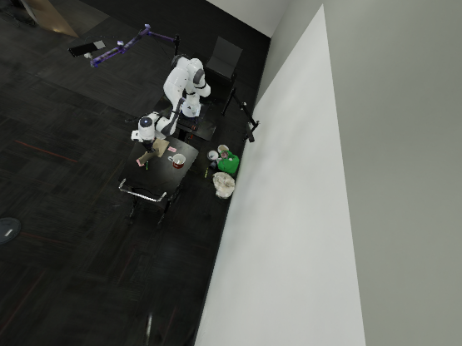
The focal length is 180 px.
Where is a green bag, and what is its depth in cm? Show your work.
Location: (231, 162)
Endpoints: (219, 157), (237, 167)
Size in pixels = √((237 − 219)² + (167 − 157)²) = 21 px
True size ≈ 32.0 cm
Distance = focal length × true size ÷ size in pixels = 180 × 32.0 ÷ 21 = 274.3 cm
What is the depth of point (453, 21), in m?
0.619
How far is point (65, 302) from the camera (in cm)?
157.0
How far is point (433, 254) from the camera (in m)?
0.446
